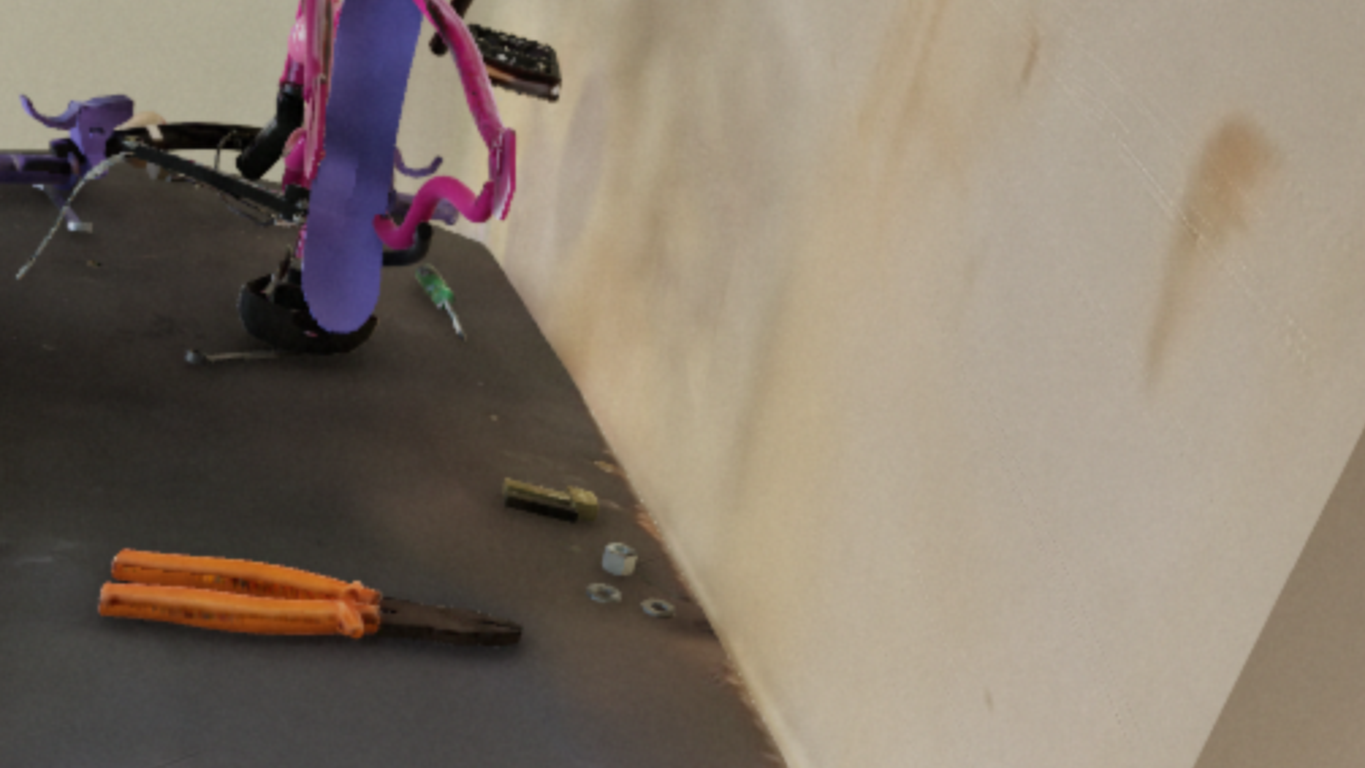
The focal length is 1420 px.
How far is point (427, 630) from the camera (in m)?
0.817
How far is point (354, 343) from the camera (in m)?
1.198
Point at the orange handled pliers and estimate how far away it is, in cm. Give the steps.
Pixel: (196, 601)
Endpoints: (108, 583), (515, 622)
Size in pixels = sqrt((515 - 108)^2 + (622 - 583)^2) = 409 px
Actual size: about 22.2 cm
Distance = focal length * actual size / size in pixels = 1420 * 22.2 / 409 = 77.1 cm
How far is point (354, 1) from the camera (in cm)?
103.5
